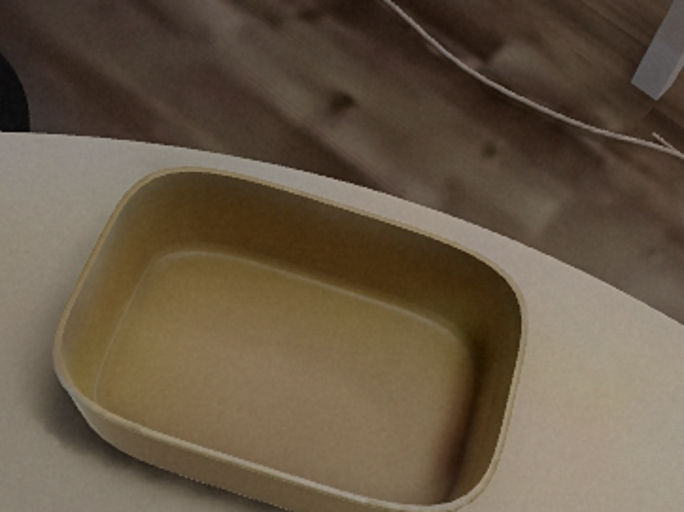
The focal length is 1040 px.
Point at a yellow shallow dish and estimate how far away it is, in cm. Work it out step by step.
Position in the image: (358, 416)
Endpoints: (77, 281), (509, 418)
Apparent span = √((509 − 77)² + (418 − 281)²) = 453 px
True span ≈ 17.2 cm
Distance = focal length × true span / apparent span = 1040 × 17.2 / 453 = 39.5 cm
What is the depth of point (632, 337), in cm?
46.4
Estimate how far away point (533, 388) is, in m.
0.444
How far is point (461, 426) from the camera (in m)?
0.427
